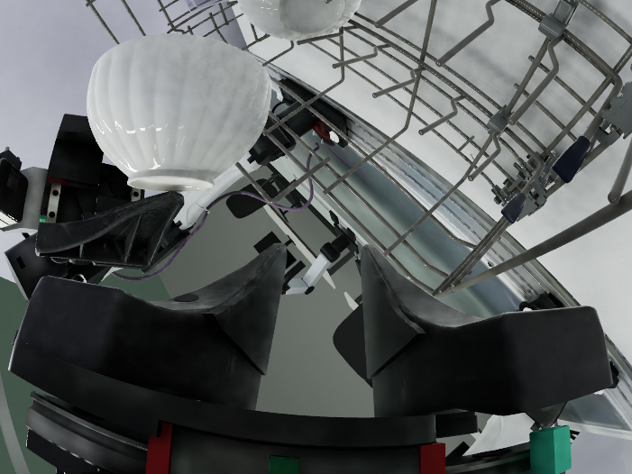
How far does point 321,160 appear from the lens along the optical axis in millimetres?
327

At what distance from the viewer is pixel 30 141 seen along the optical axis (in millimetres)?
438

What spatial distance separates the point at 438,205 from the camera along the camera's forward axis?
29.3 centimetres

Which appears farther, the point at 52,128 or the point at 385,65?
the point at 52,128

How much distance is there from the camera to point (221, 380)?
0.238ft

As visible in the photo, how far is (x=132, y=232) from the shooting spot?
0.667ft

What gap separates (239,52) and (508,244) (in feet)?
1.256

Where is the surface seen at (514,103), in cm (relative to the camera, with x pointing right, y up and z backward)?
(14.5, 9.9, -17.8)

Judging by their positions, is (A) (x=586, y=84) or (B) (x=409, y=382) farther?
(A) (x=586, y=84)

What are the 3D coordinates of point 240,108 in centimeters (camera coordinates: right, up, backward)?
(-3.9, 6.5, -14.4)

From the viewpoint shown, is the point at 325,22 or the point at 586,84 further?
the point at 325,22

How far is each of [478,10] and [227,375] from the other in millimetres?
284

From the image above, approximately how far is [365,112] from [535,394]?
18.31 inches

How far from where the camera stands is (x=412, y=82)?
8.25 inches

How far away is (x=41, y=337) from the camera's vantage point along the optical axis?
0.030m

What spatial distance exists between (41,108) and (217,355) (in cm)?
71.0

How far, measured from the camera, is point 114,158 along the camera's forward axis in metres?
0.142
